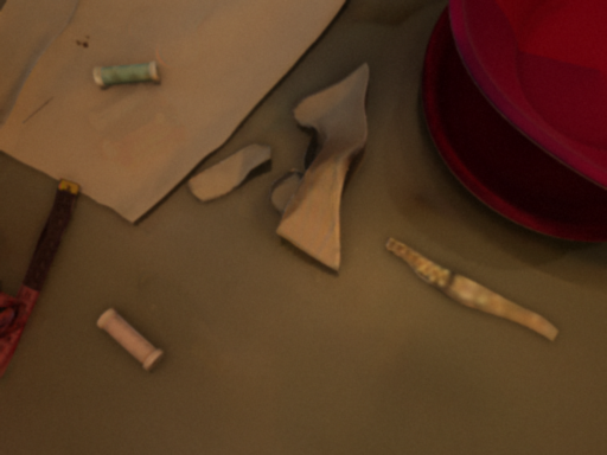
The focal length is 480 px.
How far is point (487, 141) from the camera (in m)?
0.424
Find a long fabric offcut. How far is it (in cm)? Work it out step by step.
Pixel: (475, 296)
Edge pixels: (385, 249), (554, 338)
Size in pixels = sqrt((554 - 385)^2 + (338 - 249)^2) = 191 px
Actual size ≈ 15.6 cm
Depth = focal length * actual size / size in pixels = 480 * 15.6 / 191 = 39.2 cm
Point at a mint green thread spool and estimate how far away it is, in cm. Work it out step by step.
Pixel: (140, 71)
Edge pixels: (93, 77), (159, 71)
Size in pixels = sqrt((159 - 93)^2 + (77 - 71)^2) = 66 px
Actual size ≈ 5.8 cm
Depth = focal length * actual size / size in pixels = 480 * 5.8 / 66 = 42.2 cm
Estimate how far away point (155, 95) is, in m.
0.445
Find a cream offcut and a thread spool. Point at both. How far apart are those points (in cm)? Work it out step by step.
Cream offcut: pixel (218, 183), depth ≈ 42.9 cm
Thread spool: pixel (141, 353), depth ≈ 39.3 cm
Offset across the image ≈ 15.4 cm
Depth offset = 42.9 - 39.3 = 3.6 cm
Distance = sqrt(offset across the image^2 + depth offset^2) = sqrt(15.4^2 + 3.6^2) = 15.8 cm
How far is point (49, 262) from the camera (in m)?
0.424
